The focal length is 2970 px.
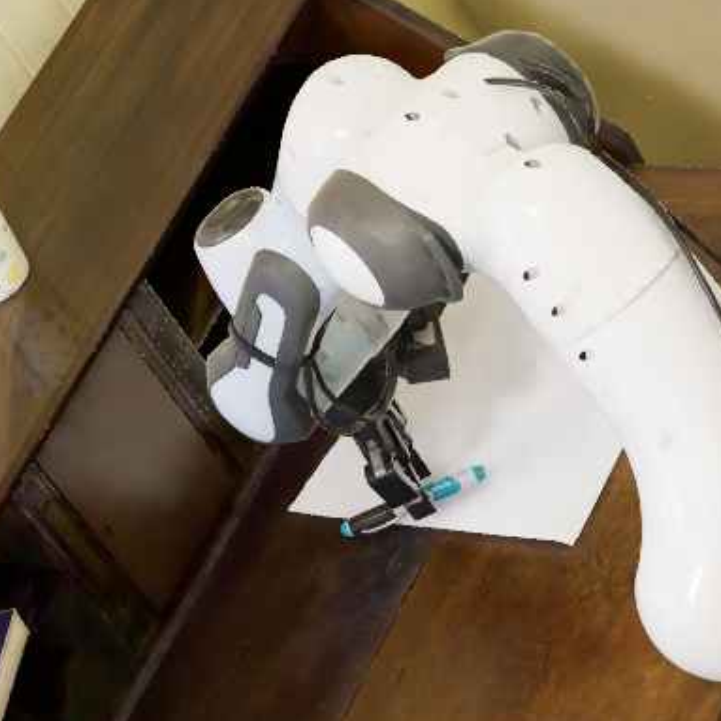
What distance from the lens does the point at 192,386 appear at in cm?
267.7

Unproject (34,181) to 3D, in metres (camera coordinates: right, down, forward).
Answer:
(-0.301, -0.165, 2.751)

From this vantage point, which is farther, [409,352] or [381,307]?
[409,352]

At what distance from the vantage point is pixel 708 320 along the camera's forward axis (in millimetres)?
1880

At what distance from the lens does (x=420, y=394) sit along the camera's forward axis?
2.705 meters

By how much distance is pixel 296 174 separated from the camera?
2060mm

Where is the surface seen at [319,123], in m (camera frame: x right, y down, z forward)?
(-0.028, -0.161, 2.014)

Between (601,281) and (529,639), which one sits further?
(529,639)

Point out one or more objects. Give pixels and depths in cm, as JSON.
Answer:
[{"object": "small cabinet door", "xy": [157, 462], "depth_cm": 264.7}]

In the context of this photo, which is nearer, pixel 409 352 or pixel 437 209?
pixel 437 209

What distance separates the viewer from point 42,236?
2.687m

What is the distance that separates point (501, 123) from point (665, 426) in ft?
0.747

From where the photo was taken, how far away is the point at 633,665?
94.05 inches

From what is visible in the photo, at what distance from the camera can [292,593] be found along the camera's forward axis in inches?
102.73

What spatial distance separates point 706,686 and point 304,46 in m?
0.842

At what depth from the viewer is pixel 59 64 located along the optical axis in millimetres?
2865

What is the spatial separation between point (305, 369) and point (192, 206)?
613 millimetres

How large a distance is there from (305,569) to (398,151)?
2.511 ft
